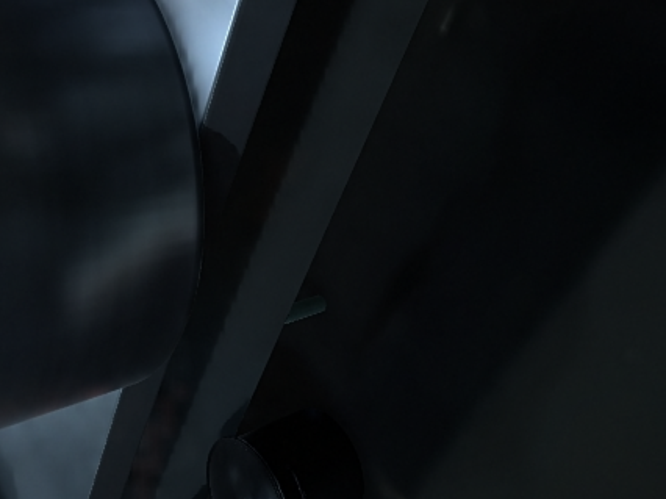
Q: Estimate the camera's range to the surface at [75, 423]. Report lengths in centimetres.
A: That's 68.8 cm.
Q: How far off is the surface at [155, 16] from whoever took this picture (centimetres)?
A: About 43.5 cm.
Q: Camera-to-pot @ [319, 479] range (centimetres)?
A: It's 152.9 cm away.
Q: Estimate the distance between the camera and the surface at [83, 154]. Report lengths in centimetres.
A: Somewhere near 39.0 cm.
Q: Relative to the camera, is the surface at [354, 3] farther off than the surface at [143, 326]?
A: yes
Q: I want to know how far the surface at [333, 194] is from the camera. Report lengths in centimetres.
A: Somewhere near 127.7 cm.
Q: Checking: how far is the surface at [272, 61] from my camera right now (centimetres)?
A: Approximately 43.4 cm.
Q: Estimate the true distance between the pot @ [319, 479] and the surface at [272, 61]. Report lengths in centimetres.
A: 124.2 cm
